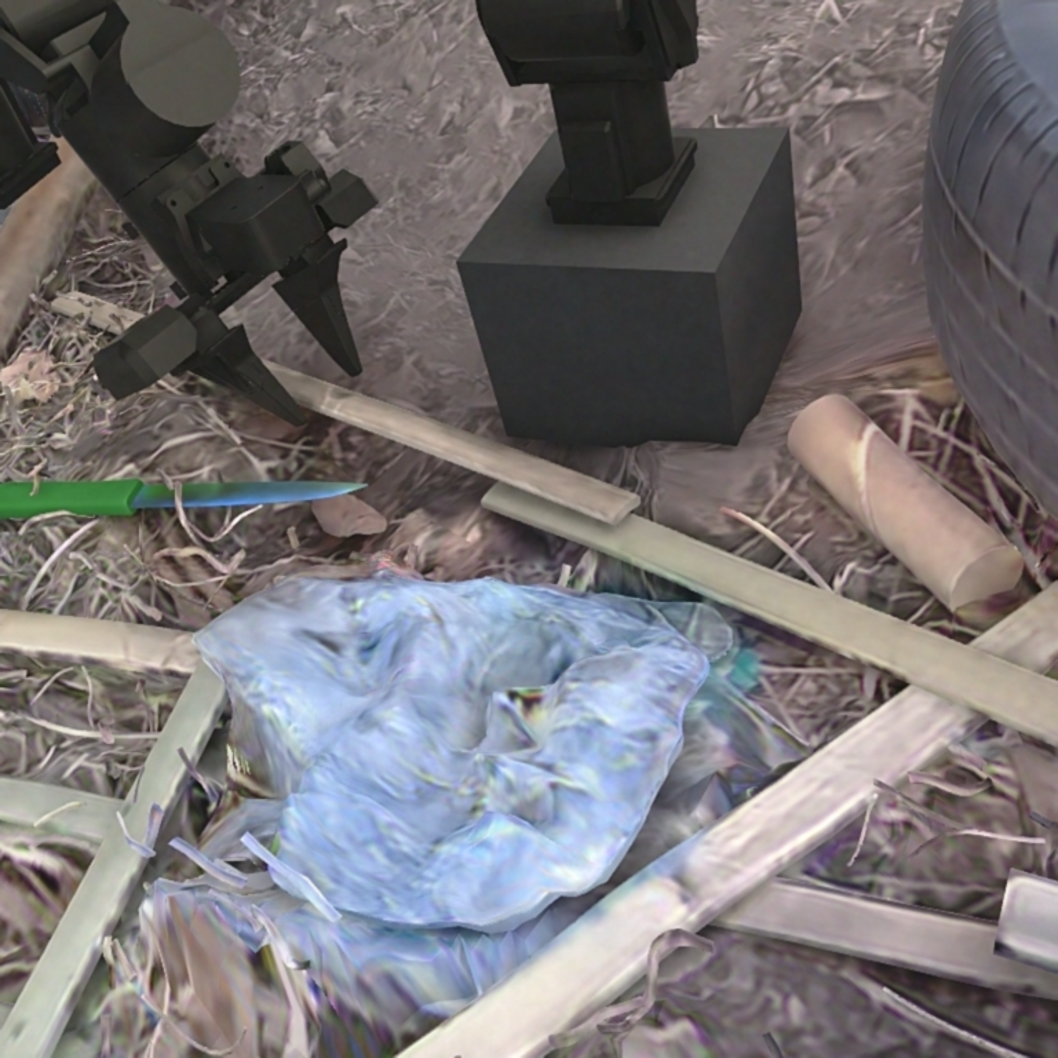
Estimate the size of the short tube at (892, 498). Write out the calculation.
Real size: about 13.1 cm
Edge pixels: (799, 415), (997, 592)
Apparent size = sqrt((997 - 799)^2 + (592 - 415)^2) = 266 px
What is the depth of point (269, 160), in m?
0.637
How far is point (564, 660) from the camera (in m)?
0.527
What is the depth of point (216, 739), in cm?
55.3
